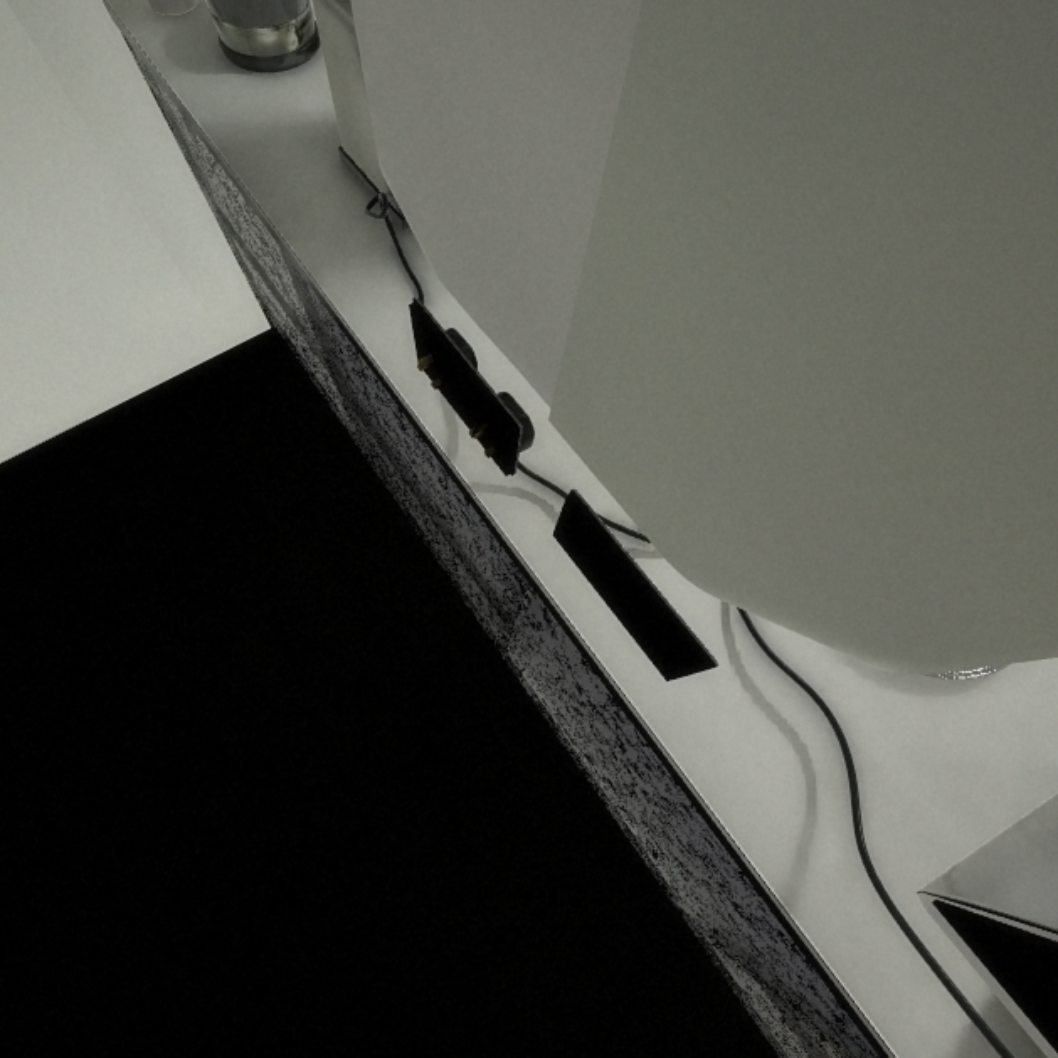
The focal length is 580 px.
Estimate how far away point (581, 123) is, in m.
0.206
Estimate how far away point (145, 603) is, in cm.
149.2
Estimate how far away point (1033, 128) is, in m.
0.108
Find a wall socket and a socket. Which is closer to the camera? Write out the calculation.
Wall socket: at (613, 572), depth: about 40.2 cm
Socket: at (471, 409), depth: about 47.4 cm
Depths: 40.2 < 47.4
Closer to the camera: wall socket
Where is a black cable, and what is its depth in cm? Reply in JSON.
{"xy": [838, 732], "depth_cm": 55.3}
